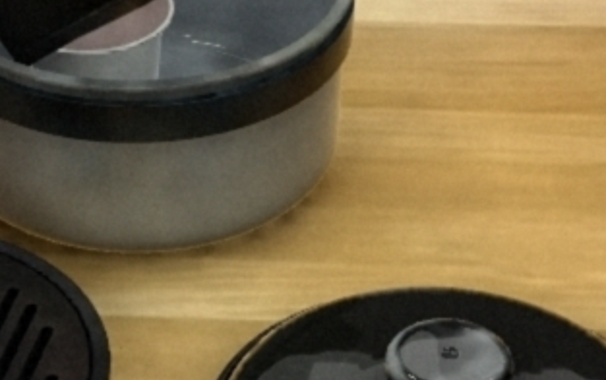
[request] What's the depth to the point at <374, 200>?
[reply] roughly 65.3cm
[request] Looking at this photo, what's the depth of the point at <244, 181>?
[reply] roughly 61.8cm
[request] Which is closer: the point at <484, 12>, the point at <256, 121>?
[reply] the point at <256, 121>
